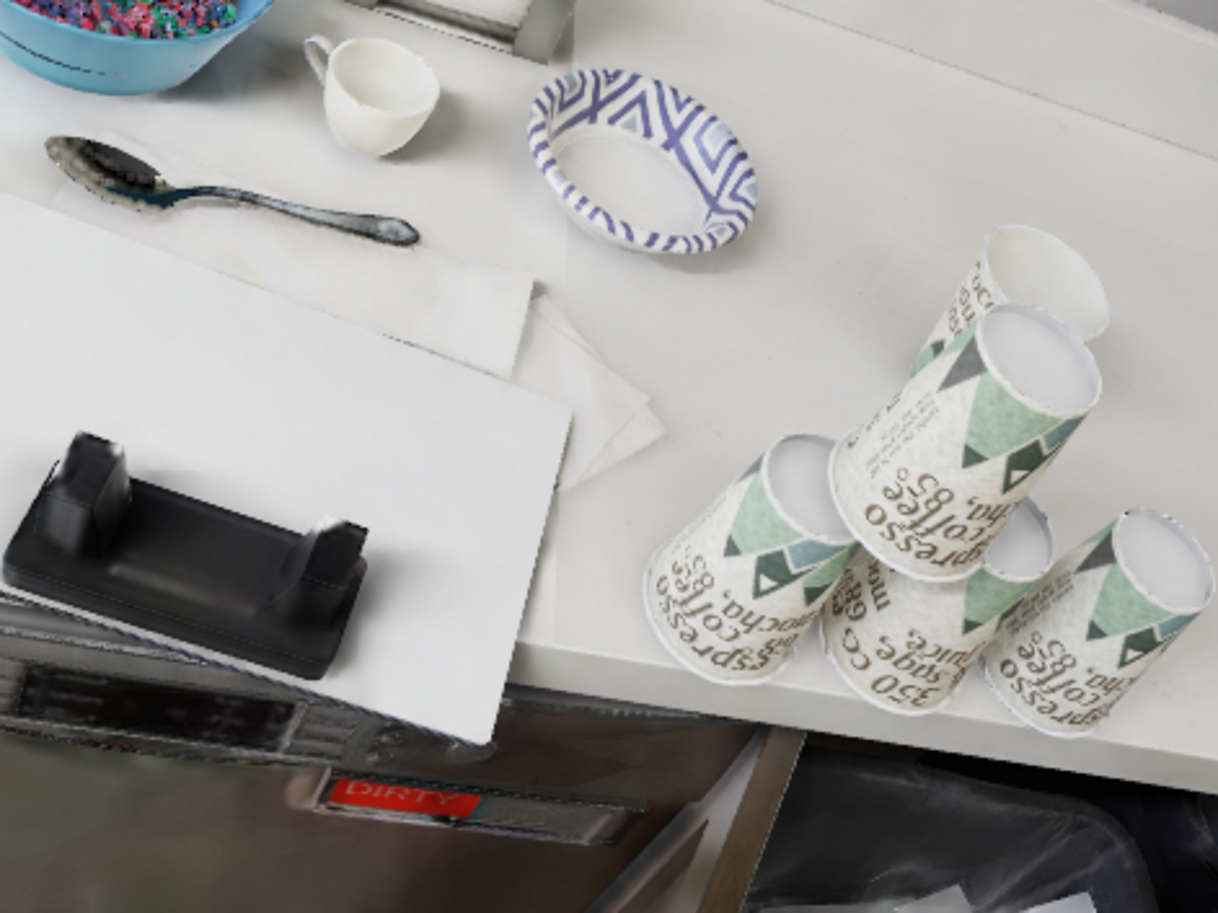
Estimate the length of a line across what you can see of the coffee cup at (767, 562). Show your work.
Physical span ≈ 7.4 cm
Edge pixels: (712, 501), (815, 615)
Apparent span = √((815 − 712)² + (615 − 501)²) = 154 px
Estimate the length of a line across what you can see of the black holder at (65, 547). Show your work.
Physical span ≈ 13.6 cm
Edge pixels: (31, 503), (351, 612)
Apparent span = √((351 − 31)² + (612 − 503)²) = 338 px
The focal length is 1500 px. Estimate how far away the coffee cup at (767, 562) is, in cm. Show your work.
Depth = focal length × physical span / apparent span = 1500 × 7.4 / 154 = 72.1 cm
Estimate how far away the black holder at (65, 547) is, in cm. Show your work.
Depth = focal length × physical span / apparent span = 1500 × 13.6 / 338 = 60.4 cm
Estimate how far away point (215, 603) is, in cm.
62.8
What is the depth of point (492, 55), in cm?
97.5
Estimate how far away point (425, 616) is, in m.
0.684
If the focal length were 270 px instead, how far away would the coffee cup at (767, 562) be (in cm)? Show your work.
Depth = focal length × physical span / apparent span = 270 × 7.4 / 154 = 13.0 cm
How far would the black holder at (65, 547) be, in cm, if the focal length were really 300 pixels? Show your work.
Depth = focal length × physical span / apparent span = 300 × 13.6 / 338 = 12.1 cm
